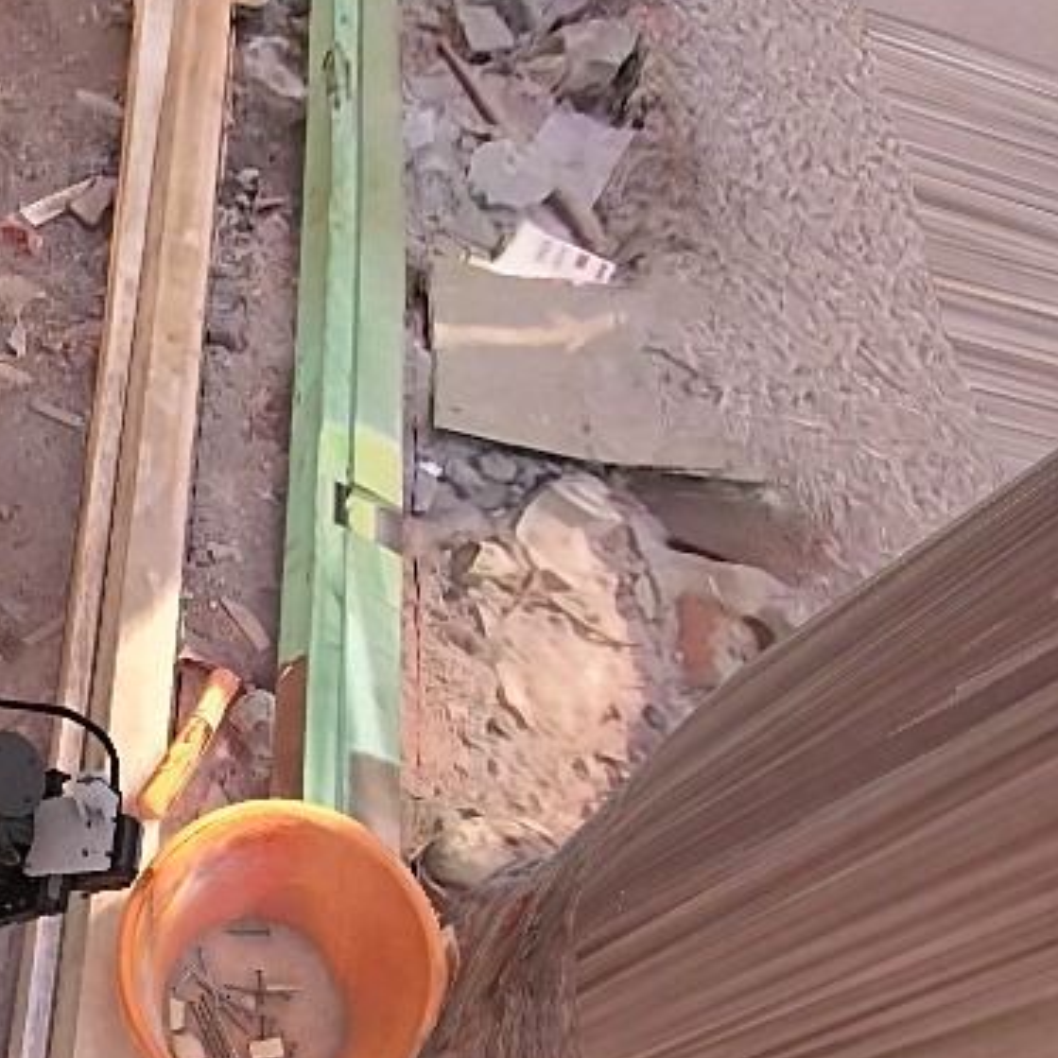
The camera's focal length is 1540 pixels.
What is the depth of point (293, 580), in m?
1.499
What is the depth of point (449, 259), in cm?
190.2
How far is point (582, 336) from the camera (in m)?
1.895
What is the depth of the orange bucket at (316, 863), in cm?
118.5
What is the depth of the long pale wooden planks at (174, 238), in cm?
168.4
